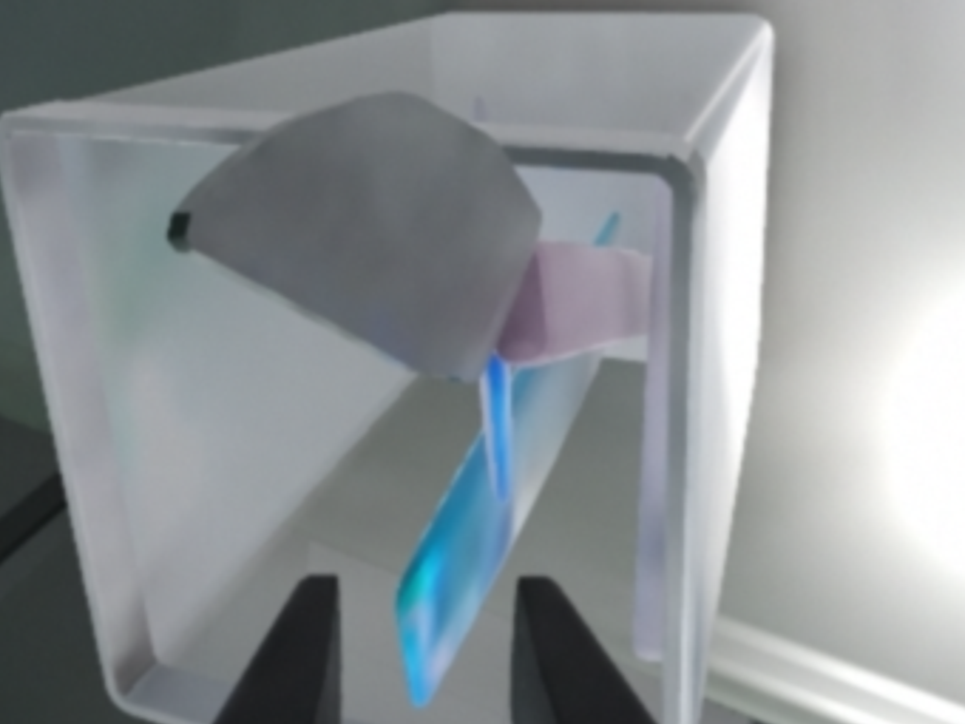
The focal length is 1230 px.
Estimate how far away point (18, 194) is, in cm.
15.3
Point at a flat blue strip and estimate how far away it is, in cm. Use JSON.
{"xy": [495, 435], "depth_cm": 13.9}
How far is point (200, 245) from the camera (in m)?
0.061
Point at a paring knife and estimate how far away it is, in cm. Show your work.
Pixel: (407, 251)
Opposite edges: (367, 351), (483, 131)
Span in pixels = √((483 - 367)² + (351 - 131)²) = 249 px
Actual span ≈ 2.0 cm
Distance from the camera = focal length × actual span / span in pixels = 1230 × 2.0 / 249 = 9.9 cm
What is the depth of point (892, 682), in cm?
26.1
